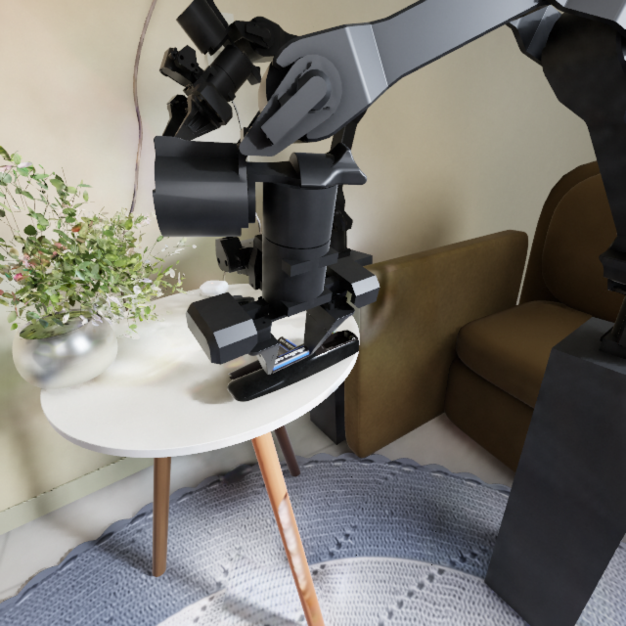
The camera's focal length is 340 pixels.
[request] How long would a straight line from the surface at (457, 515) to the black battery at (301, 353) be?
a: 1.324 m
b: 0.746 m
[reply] b
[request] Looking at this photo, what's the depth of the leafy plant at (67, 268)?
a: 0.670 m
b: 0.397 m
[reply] b
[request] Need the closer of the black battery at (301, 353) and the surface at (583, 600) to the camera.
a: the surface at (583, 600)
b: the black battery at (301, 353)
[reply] b
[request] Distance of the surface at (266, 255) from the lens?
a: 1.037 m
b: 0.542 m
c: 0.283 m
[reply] c
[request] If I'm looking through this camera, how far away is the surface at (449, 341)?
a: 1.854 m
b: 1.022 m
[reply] b
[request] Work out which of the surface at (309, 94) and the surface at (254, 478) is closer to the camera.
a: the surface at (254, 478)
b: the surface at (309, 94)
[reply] b
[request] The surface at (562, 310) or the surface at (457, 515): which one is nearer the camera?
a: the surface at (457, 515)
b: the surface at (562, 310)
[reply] a
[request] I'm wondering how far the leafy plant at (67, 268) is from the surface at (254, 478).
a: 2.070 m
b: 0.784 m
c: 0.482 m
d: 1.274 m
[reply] b
